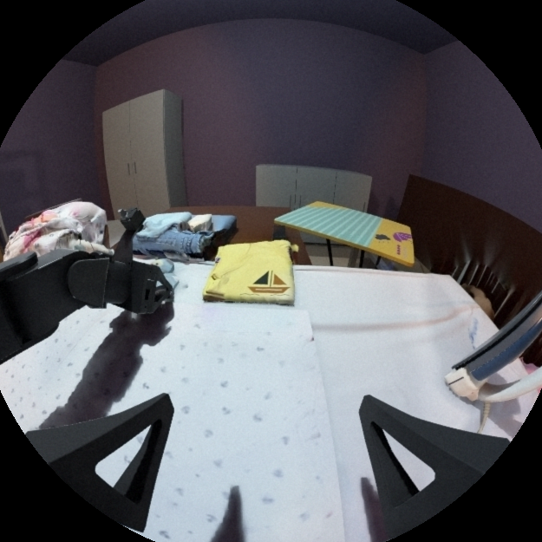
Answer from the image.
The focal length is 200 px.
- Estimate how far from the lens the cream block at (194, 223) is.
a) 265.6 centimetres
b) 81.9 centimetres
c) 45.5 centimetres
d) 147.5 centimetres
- c
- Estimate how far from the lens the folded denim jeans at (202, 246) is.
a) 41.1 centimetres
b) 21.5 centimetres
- a
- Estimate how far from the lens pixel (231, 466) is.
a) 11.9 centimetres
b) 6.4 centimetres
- a
